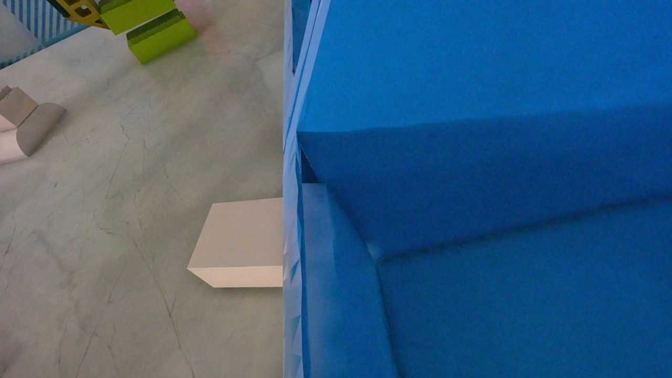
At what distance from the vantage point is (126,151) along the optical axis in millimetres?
247

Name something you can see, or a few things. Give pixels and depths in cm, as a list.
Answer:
- white toy brick [45,114]: 30.5 cm

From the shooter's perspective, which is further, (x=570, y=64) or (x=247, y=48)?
(x=247, y=48)

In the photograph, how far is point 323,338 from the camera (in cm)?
7.0

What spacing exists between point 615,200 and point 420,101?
0.09m

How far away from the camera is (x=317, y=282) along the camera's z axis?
0.08 m

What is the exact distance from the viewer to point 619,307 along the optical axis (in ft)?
0.34

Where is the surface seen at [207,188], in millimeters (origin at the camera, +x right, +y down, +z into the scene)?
(-75, 0, 196)

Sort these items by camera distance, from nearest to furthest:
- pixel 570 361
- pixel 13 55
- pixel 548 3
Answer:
1. pixel 548 3
2. pixel 570 361
3. pixel 13 55

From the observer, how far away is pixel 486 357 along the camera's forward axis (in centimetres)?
10.5

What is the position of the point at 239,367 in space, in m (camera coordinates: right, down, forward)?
(-0.037, 0.068, 0.127)

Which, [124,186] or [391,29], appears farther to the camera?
[124,186]

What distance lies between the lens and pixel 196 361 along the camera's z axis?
0.434 feet

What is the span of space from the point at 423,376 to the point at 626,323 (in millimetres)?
63

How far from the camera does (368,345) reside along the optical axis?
0.283 ft

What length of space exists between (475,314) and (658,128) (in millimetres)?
76

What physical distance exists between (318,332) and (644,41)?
0.315 ft

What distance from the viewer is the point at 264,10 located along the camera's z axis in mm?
345
